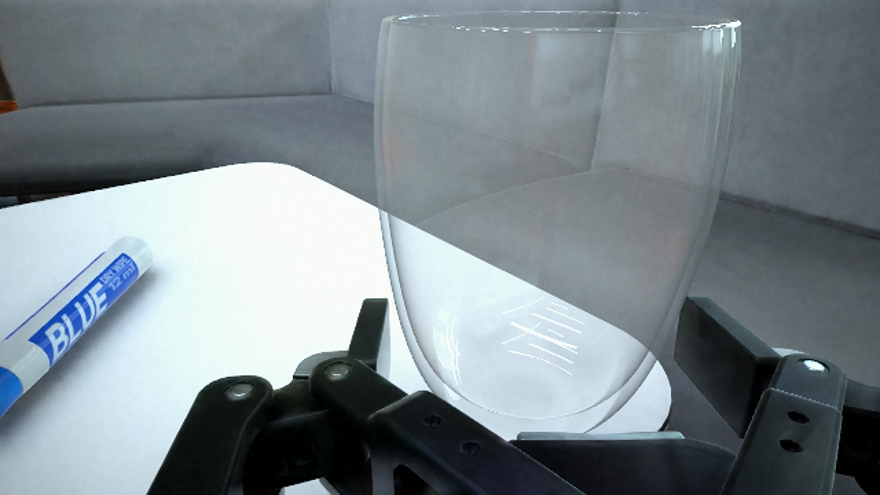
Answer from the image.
is the marker seen at column 76, row 312 more right than the gripper fingers
Reply YES or NO. NO
Tell me which way, left or right, the TCP should go for the spot at column 249, row 176. Relative to the end effector, the spot at column 249, row 176 falls on the left.
Measure how far the marker seen at column 76, row 312 sits above or below the gripper's centerline in the wrist view. In the gripper frame, the marker seen at column 76, row 312's up/down displacement from the approach line is 14 mm down.
Tool tip moves 54 mm along its heading. Still short of the marker seen at column 76, row 312 afterwards? Reply YES or NO. NO
How big is the sideways gap from the hand to the spot at column 107, row 290, and which way? The arm's lateral step to align the jaws with the spot at column 107, row 290 is 162 mm left.
How far sideways must you move the gripper to be aligned with the spot at column 8, row 286? Seen from the wrist camera, the spot at column 8, row 286 is offset from the fingertips by 224 mm left.
how much further does the gripper need to advance to be level with the spot at column 8, row 286 The fingertips would draw even with the spot at column 8, row 286 after a forward move of 74 mm.
